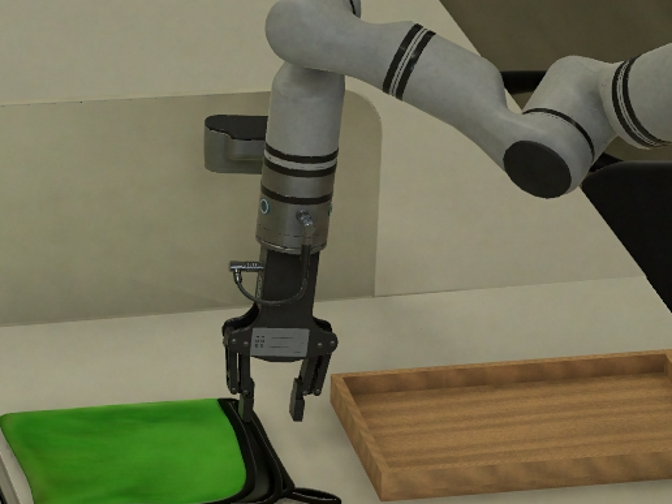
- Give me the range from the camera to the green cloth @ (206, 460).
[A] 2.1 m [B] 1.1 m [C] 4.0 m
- C
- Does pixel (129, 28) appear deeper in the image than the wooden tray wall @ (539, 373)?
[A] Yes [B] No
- A
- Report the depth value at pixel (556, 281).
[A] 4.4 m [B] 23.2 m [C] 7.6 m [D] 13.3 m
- A
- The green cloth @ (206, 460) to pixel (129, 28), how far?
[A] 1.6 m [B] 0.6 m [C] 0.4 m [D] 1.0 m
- D
